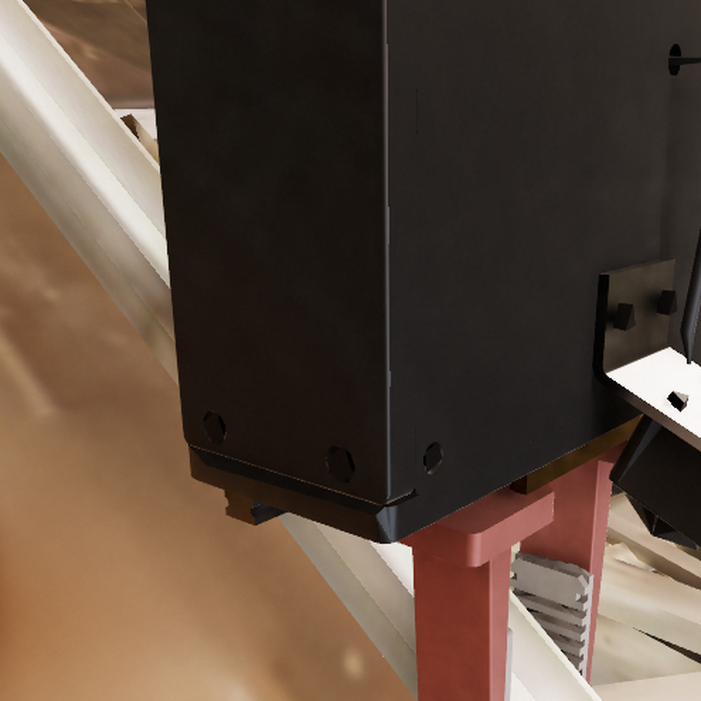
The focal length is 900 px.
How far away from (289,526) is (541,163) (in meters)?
0.118

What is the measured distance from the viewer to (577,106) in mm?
141

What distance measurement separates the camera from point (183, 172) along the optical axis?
135 millimetres

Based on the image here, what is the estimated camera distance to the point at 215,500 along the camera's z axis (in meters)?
0.282

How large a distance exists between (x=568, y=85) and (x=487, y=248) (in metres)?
0.030

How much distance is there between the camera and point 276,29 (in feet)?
0.386

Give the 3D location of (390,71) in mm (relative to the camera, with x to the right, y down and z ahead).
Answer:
(5, -32, 108)

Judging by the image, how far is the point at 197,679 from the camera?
0.235 m

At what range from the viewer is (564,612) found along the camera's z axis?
20.4 cm

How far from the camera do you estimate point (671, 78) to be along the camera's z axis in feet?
0.538

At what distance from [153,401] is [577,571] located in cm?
15.7

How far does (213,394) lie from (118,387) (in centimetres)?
16.8

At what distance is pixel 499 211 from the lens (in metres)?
0.129

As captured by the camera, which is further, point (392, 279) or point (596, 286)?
point (596, 286)

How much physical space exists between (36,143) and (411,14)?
184mm

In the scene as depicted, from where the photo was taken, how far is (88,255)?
10.11 inches

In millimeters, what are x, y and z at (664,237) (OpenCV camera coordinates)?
(60, -21, 173)

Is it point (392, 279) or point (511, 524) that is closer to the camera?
point (392, 279)

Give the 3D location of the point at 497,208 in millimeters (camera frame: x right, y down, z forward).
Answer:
(21, -19, 129)
